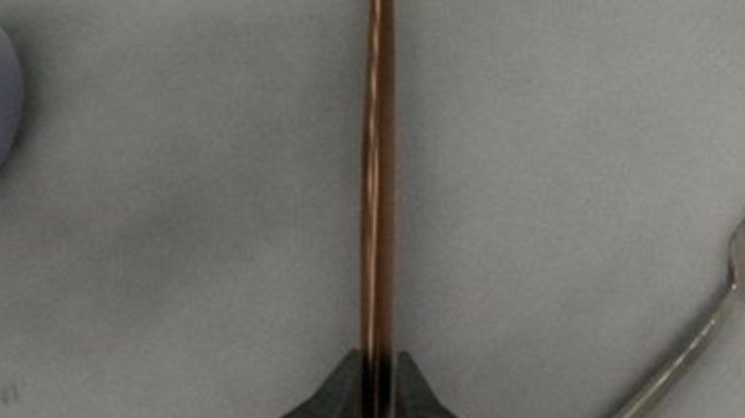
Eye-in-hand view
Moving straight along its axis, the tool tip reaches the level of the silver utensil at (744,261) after 2.3 inches.
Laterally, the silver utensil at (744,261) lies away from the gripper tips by 5.2 inches right.
